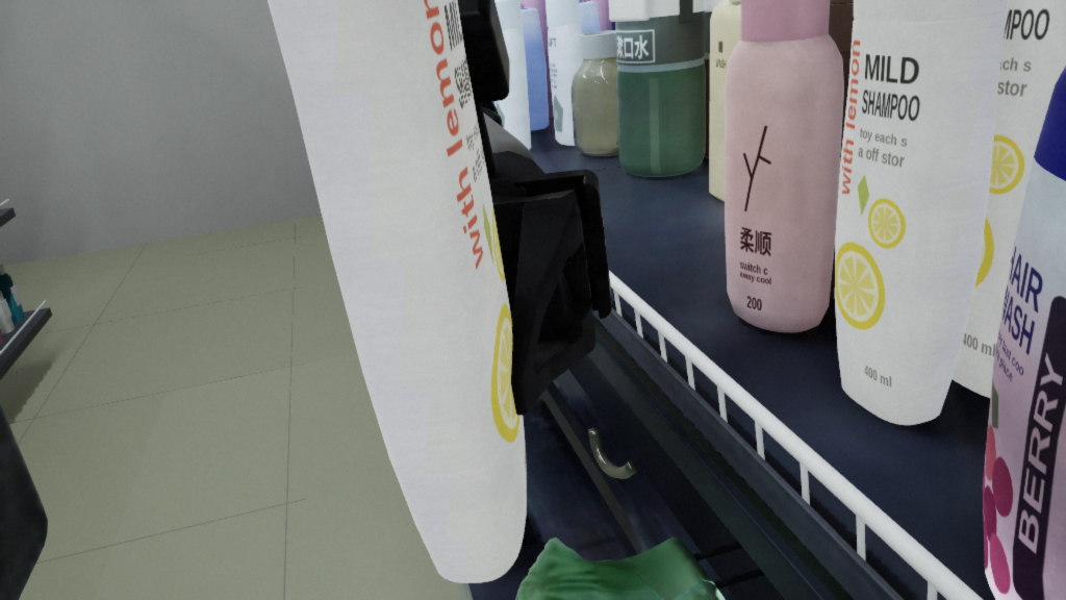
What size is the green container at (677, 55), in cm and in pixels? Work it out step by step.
Physical size ≈ 14.6 cm
Opposite edges: (659, 16), (662, 176)
Size in pixels = √((662 - 659)² + (176 - 16)²) = 160 px
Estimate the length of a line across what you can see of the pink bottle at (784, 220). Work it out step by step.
Physical size ≈ 14.8 cm
Opposite edges: (784, 41), (784, 332)
Size in pixels = 332 - 41 = 291 px
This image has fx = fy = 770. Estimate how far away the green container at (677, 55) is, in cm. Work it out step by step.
Distance = focal length · physical size / size in pixels = 770 · 14.6 / 160 = 70.3 cm
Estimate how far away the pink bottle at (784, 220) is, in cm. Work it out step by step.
Distance = focal length · physical size / size in pixels = 770 · 14.8 / 291 = 39.2 cm
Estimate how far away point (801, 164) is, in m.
0.37
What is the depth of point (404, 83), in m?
0.18
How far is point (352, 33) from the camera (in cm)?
17.4
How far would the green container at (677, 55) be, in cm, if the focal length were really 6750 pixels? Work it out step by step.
Distance = focal length · physical size / size in pixels = 6750 · 14.6 / 160 = 615.9 cm
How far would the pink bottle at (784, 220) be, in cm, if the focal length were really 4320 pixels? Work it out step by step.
Distance = focal length · physical size / size in pixels = 4320 · 14.8 / 291 = 219.7 cm
